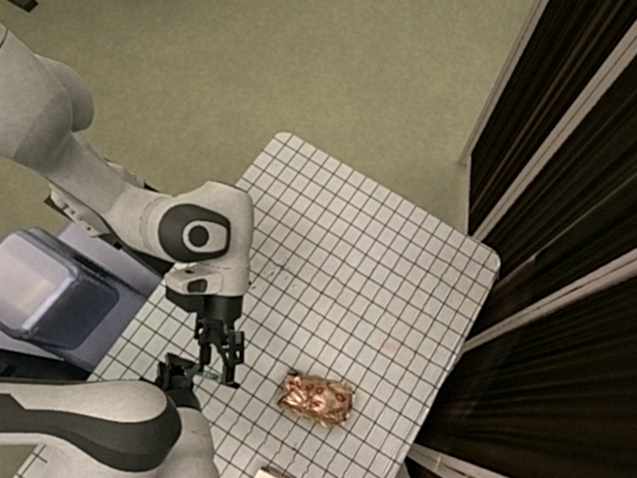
distance from the spot at pixel [530, 11] to the gold foil snack bag at [336, 398] in millimeters? Reply in plain English. Answer: About 1306 millimeters, straight-line.
I want the depth gap: how far behind the spot at pixel [456, 249] is the spot at pixel [484, 133] in millimeters? Reply in plain English. Answer: 702 millimeters farther.
Verify: the gold foil snack bag at [336, 398] has smaller depth from the camera than the spot at pixel [530, 11]. Answer: yes
Tell me the distance from the viewpoint to the spot at pixel [84, 342]. Report lengths in millimeters. Reply in plain English. Answer: Its depth is about 1089 millimeters.
If I'm looking through this camera, how far away is the spot at pixel [446, 369] in millimeters? Reply in plain English. Answer: It's roughly 852 millimeters from the lens.
Quick check: how far is the spot at pixel [484, 133] from the spot at pixel [571, 213] in millimeters? Reply in plain English. Answer: Just about 913 millimeters.
Compute the depth of the spot at pixel [570, 272] in camera coordinates. Report lengths in millimeters. Reply in plain English. Answer: The camera is 801 millimeters from the spot at pixel [570, 272].
Compute the depth of the spot at pixel [571, 213] in camera coordinates. Report lengths in millimeters. Reply in plain English. Answer: 859 millimeters or so.
